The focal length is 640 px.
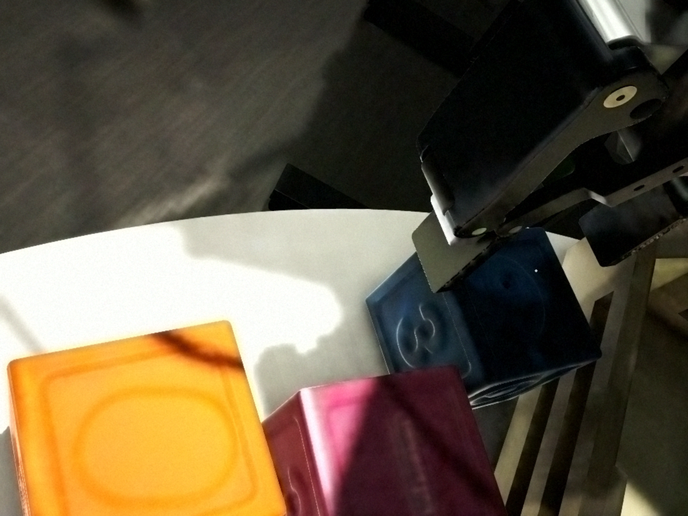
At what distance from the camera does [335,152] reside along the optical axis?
129.9 centimetres

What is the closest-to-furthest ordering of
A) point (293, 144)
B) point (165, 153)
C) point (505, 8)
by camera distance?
point (165, 153), point (293, 144), point (505, 8)

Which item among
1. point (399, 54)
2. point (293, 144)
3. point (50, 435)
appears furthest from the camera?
point (399, 54)

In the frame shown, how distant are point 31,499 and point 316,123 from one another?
4.017ft

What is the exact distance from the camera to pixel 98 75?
3.760 ft

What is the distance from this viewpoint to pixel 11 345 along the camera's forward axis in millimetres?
197

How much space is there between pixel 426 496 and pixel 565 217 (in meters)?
1.437

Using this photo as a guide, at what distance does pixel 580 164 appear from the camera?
0.502ft

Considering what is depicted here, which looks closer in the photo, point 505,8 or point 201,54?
point 201,54

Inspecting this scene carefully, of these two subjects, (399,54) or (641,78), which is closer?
(641,78)

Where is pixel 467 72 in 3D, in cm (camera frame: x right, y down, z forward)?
(2.7, -4.0, 13.9)

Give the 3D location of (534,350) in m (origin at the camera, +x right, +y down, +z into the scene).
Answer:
(0.064, 0.031, 0.213)

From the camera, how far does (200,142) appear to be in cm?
117.1

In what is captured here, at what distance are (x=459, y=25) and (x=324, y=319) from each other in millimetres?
1623

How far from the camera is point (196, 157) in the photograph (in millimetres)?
1151

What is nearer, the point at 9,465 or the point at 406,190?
the point at 9,465

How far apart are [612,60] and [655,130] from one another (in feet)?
0.134

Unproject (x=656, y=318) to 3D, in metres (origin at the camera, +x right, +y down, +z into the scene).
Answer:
(0.157, 0.030, 0.320)

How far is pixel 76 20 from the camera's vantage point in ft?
3.884

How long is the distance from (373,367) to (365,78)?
1.278 meters

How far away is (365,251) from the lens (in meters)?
0.272

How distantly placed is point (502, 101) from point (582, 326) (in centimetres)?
12.3

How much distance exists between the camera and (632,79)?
4.34 inches
